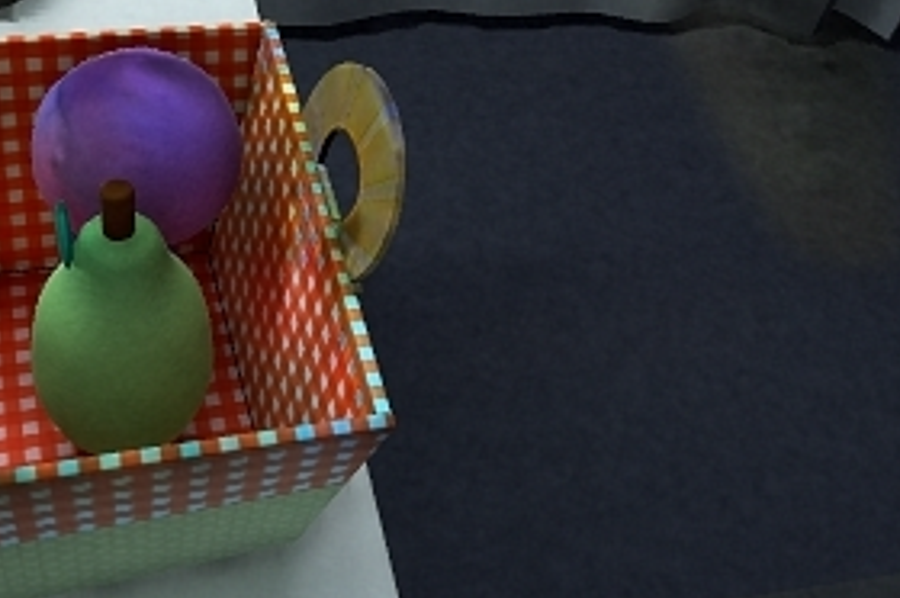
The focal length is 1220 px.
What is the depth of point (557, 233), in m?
1.644
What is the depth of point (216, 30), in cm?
44.9
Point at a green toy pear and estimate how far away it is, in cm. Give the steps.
Pixel: (139, 368)
Opposite edges: (36, 318), (208, 318)
Apparent size = 208 - 36 = 172 px
Actual size: about 5.3 cm
Depth = focal length * actual size / apparent size = 1220 * 5.3 / 172 = 37.6 cm
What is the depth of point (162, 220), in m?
0.405
